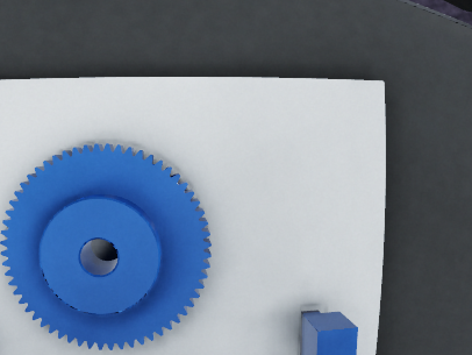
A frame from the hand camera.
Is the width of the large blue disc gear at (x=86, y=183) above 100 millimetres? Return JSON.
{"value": false}

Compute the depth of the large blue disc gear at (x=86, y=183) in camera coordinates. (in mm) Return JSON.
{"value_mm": 150}

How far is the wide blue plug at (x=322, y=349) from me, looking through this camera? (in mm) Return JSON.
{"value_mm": 134}

